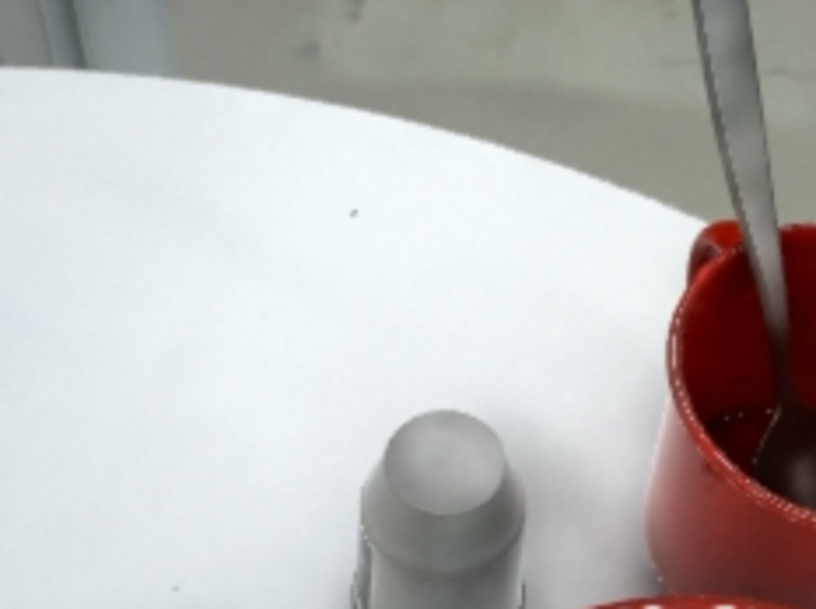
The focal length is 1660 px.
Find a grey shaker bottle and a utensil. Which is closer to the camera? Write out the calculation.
Grey shaker bottle: pixel (467, 572), depth ~ 38.0 cm
Utensil: pixel (810, 460), depth ~ 43.5 cm
Depths: 38.0 < 43.5
Answer: grey shaker bottle
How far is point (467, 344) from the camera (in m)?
0.479
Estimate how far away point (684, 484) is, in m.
0.397
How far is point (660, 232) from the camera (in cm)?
51.0
